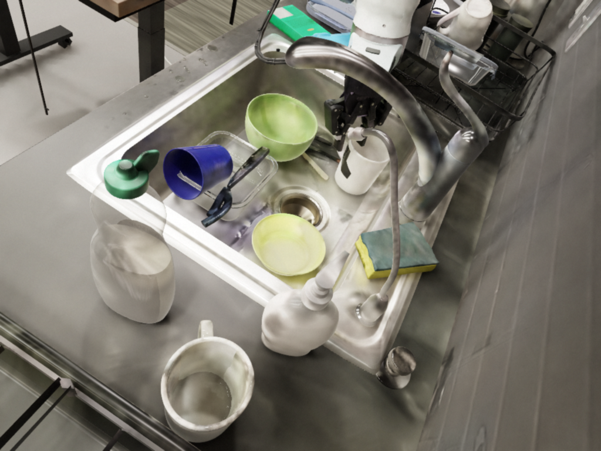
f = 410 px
closer one (the clear dish soap bottle near 130,254, the yellow green bowl near 282,242): the clear dish soap bottle
closer one (the white mug near 208,374, pixel 209,175): the white mug near 208,374
closer one (the tap spout near 345,61, pixel 306,435): pixel 306,435
closer one (pixel 336,349, the blue container near 217,167): pixel 336,349
closer one (the black dish rack near 492,110, the white hand soap bottle near 292,334): the white hand soap bottle
closer one (pixel 462,413, pixel 240,112): pixel 462,413
pixel 500,447 vs pixel 240,423 nearer: pixel 500,447
